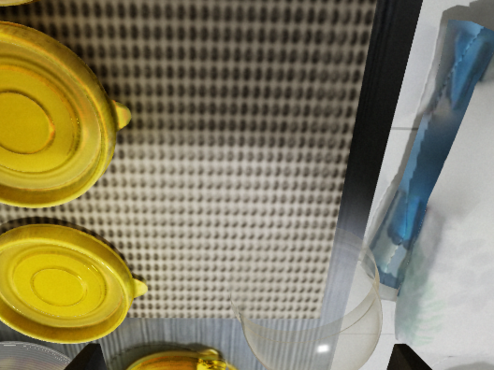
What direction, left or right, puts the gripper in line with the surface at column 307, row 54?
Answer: right
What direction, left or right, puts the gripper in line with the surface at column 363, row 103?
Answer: right
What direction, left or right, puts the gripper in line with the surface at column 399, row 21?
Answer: right
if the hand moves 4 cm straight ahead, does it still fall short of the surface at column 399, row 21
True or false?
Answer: True
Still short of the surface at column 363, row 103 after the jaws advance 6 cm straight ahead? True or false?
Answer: True
